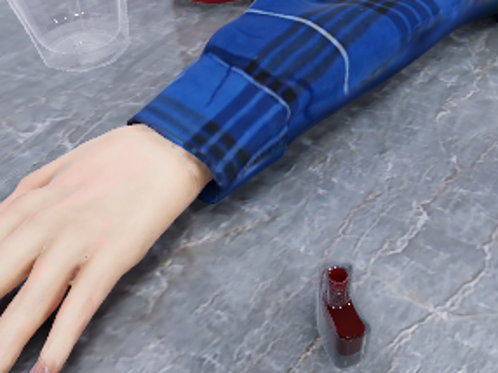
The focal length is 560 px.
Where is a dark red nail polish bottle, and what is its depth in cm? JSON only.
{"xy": [336, 314], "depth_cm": 22.7}
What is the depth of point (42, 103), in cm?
37.2
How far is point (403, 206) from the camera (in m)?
0.30
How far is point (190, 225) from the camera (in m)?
0.30
